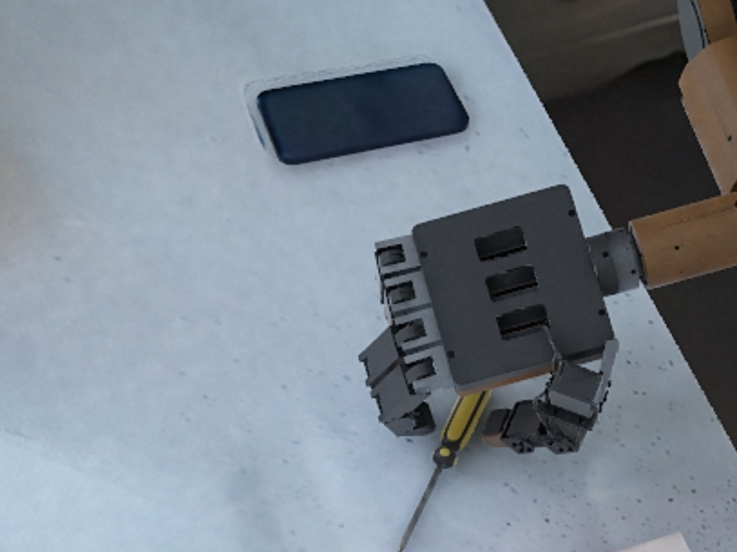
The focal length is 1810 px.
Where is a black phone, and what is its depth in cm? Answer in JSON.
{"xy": [366, 116], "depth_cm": 159.5}
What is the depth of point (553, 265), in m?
1.287
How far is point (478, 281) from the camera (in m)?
1.290
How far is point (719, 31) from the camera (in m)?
1.449
